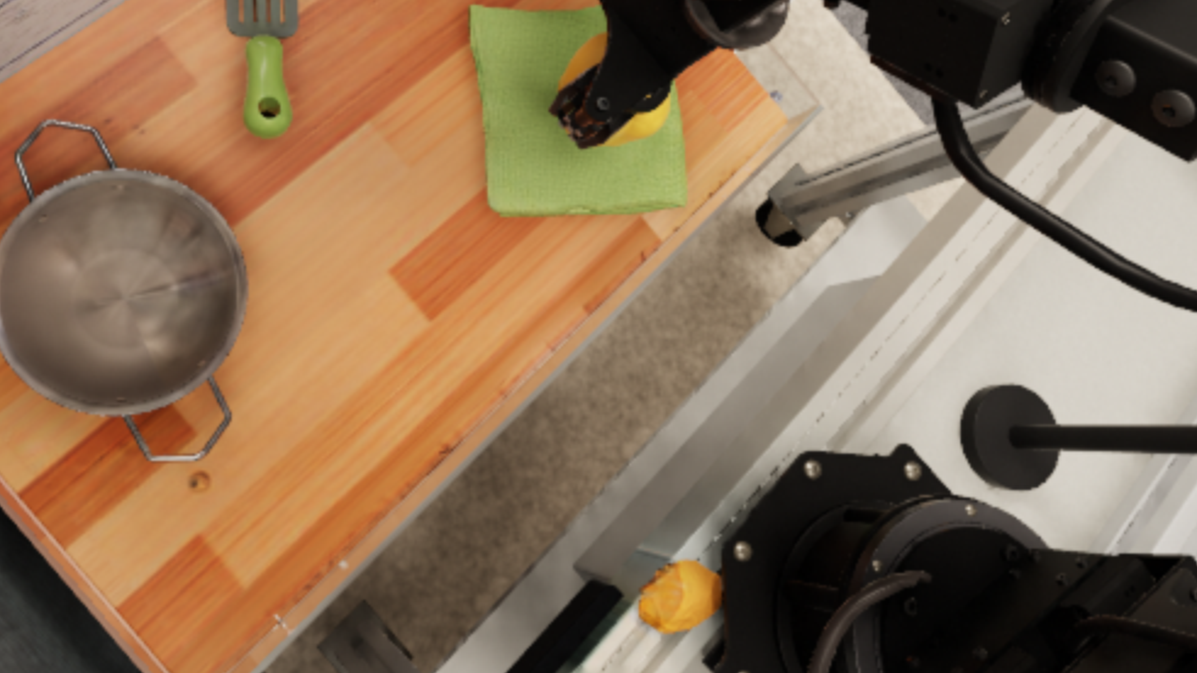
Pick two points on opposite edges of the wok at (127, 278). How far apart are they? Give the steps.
True span ≈ 10.0 cm
Endpoints: (51, 401), (186, 185)
Apparent span = √((186 - 51)² + (401 - 185)²) = 255 px
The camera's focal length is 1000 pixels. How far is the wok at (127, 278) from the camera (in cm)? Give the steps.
Depth = focal length × true span / apparent span = 1000 × 10.0 / 255 = 39.2 cm
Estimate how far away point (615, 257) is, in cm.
49.6
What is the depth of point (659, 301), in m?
1.079
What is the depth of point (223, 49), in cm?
46.4
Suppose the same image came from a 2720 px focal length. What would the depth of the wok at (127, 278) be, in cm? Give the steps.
Depth = focal length × true span / apparent span = 2720 × 10.0 / 255 = 106.7 cm
